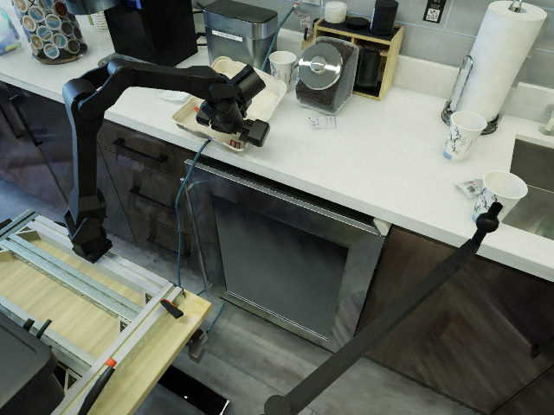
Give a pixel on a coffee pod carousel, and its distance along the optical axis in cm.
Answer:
(81,53), 146.6 cm

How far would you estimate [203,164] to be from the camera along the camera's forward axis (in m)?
1.14

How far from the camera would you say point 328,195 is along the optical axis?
1004 millimetres

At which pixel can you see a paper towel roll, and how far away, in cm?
(503, 41), 97.8 cm

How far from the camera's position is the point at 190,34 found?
4.750ft

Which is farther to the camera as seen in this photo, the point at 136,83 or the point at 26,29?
the point at 26,29

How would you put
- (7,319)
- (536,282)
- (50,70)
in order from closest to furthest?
(7,319) < (536,282) < (50,70)

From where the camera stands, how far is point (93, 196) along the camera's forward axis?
2.674 feet

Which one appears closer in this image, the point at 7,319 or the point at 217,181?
the point at 7,319

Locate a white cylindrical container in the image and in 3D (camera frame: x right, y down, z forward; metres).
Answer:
(337,13), at (0.189, -0.609, 1.220)

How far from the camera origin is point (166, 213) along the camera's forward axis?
4.928ft

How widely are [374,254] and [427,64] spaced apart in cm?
68.0

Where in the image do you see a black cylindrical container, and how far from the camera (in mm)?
(381, 19), 1149 mm

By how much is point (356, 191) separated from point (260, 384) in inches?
36.11

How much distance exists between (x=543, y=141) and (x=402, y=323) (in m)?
0.69

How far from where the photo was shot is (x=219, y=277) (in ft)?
5.00

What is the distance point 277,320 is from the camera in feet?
5.00

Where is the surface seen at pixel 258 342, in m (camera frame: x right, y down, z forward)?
(-0.077, 0.559, 1.604)

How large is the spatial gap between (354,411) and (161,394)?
71.9 centimetres

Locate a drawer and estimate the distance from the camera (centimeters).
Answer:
(159, 185), 139.6 centimeters

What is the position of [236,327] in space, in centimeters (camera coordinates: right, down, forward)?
(-17.1, 50.9, 165.1)

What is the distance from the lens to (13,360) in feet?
1.95
